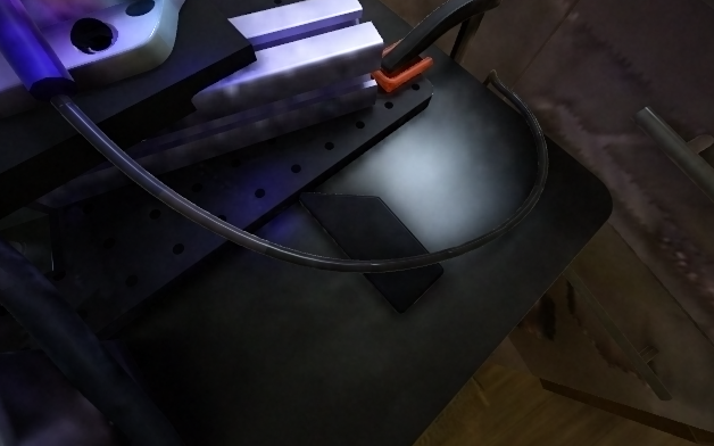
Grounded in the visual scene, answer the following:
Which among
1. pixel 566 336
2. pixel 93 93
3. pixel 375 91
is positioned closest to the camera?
pixel 93 93

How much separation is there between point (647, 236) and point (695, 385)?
145 mm

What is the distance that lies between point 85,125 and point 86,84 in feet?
0.104

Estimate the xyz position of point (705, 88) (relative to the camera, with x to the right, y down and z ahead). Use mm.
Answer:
(205, -79, 155)

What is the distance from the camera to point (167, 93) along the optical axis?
0.113 m

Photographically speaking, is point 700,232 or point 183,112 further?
point 700,232

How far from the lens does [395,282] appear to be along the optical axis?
0.478ft

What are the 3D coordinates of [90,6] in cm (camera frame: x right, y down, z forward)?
(-10.6, -8.6, 10.6)

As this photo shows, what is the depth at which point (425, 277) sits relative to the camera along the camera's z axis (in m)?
0.147

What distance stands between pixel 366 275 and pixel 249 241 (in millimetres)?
70

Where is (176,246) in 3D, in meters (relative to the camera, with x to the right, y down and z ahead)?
(-0.095, 0.012, 0.143)

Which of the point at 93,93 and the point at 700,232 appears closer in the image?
the point at 93,93

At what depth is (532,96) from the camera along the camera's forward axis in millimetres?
248

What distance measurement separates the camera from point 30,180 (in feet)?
0.338

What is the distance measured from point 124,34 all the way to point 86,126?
0.045 m

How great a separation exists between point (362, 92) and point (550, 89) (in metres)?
0.184

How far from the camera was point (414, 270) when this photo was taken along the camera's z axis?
0.485 feet

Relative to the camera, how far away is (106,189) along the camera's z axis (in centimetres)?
14.8

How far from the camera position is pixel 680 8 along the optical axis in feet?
0.495

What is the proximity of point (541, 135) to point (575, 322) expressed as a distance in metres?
0.272

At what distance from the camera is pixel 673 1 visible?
15.2 cm

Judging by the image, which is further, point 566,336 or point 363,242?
point 566,336

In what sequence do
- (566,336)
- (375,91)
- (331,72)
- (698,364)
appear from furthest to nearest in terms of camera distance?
1. (566,336)
2. (698,364)
3. (375,91)
4. (331,72)
